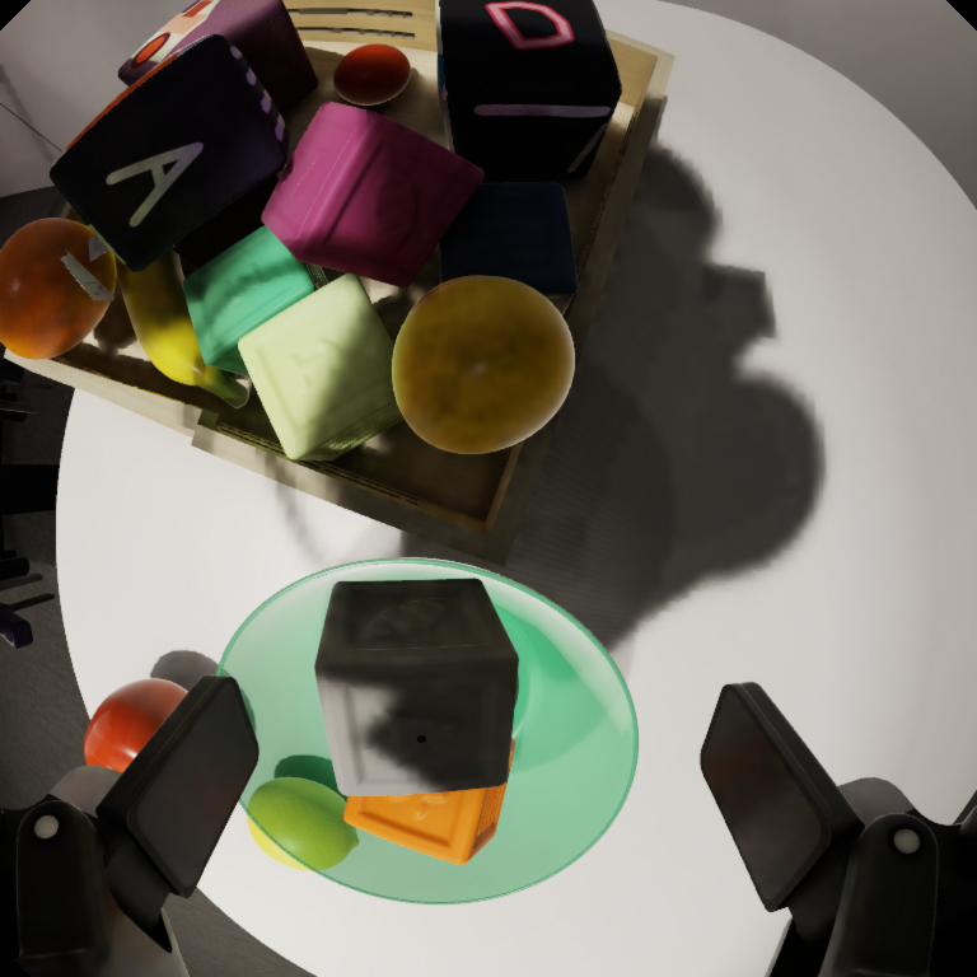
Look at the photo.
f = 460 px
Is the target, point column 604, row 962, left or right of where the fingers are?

Right

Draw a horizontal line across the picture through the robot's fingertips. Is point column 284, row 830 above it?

No

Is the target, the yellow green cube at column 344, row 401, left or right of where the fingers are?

Left

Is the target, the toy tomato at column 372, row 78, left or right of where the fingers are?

Left

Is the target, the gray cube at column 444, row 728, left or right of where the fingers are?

Left

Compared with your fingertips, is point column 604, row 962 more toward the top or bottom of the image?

Bottom

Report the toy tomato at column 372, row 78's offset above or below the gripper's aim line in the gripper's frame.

Up 234 mm

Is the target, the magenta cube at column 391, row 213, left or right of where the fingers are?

Left

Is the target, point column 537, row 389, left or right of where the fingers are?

Right

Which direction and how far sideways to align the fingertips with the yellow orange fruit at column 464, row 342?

Left 4 mm

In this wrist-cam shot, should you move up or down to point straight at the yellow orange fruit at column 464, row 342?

Up

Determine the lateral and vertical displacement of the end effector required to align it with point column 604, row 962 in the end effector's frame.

Right 99 mm, then down 379 mm

